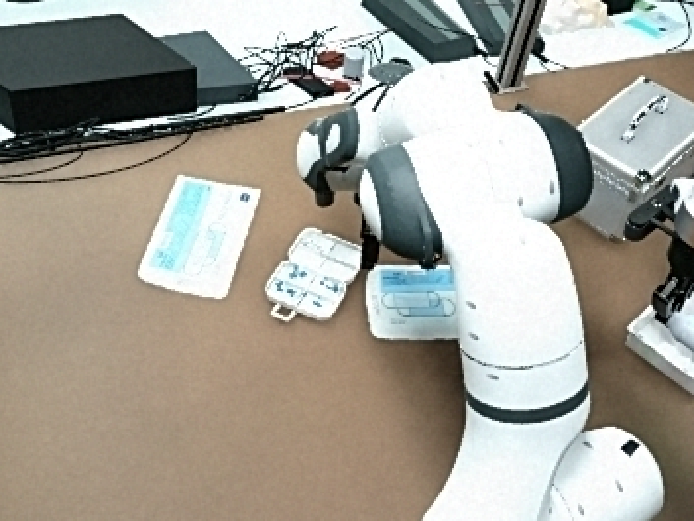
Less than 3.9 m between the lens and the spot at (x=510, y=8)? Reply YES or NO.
YES
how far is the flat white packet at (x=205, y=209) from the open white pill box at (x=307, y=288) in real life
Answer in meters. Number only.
0.24
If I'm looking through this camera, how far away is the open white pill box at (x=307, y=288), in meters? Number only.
1.57
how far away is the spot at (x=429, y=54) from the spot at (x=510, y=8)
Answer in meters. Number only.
0.23
